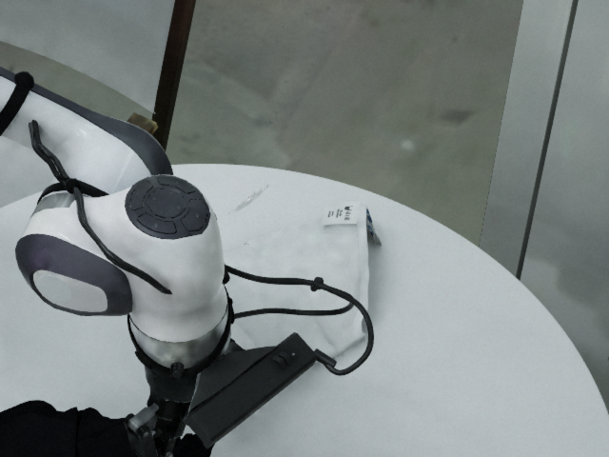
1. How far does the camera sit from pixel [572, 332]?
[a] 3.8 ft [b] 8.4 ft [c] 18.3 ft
b
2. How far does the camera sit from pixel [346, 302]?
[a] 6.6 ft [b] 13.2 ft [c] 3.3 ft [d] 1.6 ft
a
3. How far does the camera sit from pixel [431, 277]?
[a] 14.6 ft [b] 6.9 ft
b
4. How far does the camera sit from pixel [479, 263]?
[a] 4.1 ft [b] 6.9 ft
b
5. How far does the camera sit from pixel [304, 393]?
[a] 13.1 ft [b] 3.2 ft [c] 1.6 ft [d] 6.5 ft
d
